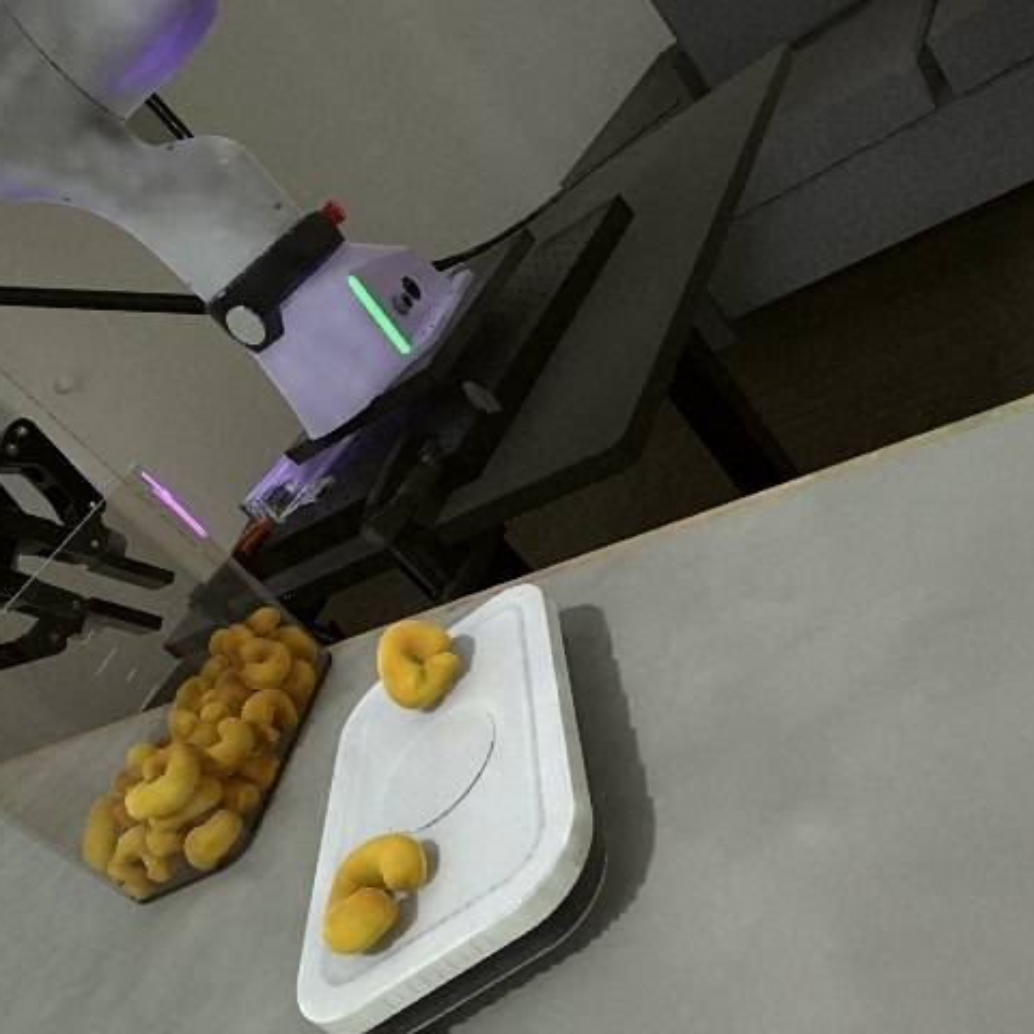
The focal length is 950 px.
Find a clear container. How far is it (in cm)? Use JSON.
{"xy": [156, 733], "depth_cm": 42.3}
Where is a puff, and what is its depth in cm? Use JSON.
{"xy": [362, 920], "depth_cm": 26.5}
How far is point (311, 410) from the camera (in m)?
0.803
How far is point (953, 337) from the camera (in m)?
1.821
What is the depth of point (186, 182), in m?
0.718
